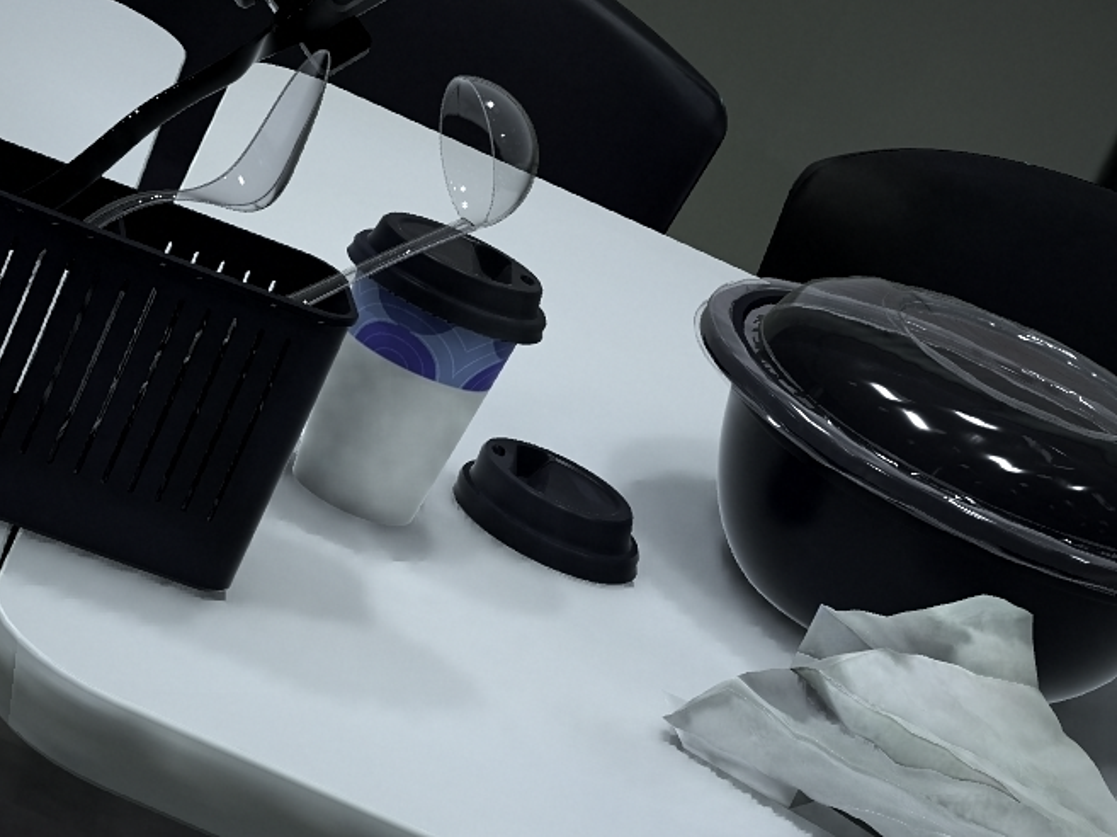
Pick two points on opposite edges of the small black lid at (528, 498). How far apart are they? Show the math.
Actual span ~ 7.9 cm
Edges: (464, 466), (639, 553)
Span in the image = sqrt((639 - 464)**2 + (553 - 466)**2) = 195 px
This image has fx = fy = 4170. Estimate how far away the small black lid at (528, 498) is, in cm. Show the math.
Depth = focal length * actual span / span in the image = 4170 * 7.9 / 195 = 168.9 cm
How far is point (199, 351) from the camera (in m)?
1.421
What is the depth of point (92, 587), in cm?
141.9
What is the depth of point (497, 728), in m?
1.461
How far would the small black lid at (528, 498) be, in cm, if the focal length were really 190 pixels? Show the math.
Depth = focal length * actual span / span in the image = 190 * 7.9 / 195 = 7.7 cm
